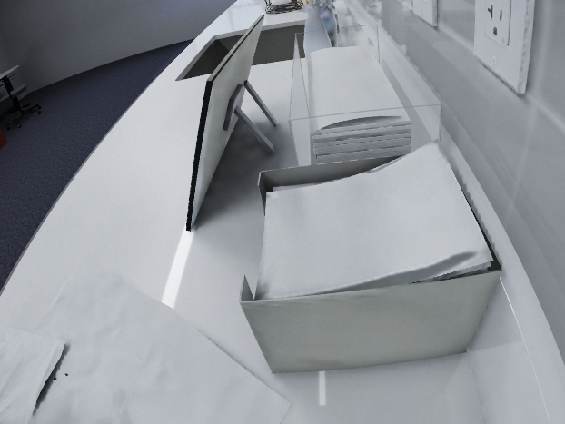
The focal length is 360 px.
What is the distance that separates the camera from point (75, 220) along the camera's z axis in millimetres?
521

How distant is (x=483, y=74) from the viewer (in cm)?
22.5

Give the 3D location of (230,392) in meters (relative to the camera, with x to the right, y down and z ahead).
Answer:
(-0.046, 0.153, 0.280)

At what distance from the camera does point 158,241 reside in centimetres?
44.4

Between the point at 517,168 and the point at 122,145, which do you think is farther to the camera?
the point at 122,145

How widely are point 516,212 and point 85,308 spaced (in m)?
0.438

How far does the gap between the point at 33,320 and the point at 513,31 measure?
554mm

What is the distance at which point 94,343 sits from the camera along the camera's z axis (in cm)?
33.6

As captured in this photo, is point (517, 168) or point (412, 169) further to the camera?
point (412, 169)

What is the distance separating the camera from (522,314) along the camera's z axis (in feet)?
0.578

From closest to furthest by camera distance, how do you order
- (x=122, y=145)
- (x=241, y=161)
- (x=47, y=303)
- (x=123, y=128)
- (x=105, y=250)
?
(x=47, y=303), (x=105, y=250), (x=241, y=161), (x=122, y=145), (x=123, y=128)

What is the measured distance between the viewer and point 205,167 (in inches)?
16.93

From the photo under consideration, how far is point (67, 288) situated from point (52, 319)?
4.7 cm

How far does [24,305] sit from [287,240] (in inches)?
15.31

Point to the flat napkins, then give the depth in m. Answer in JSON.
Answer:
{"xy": [141, 398], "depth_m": 0.285}

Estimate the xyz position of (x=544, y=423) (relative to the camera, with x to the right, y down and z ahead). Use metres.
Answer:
(0.134, 0.110, 0.130)

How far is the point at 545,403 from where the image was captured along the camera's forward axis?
0.134 meters

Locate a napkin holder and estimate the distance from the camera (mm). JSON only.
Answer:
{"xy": [397, 317], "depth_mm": 225}

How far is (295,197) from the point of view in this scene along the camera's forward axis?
307mm
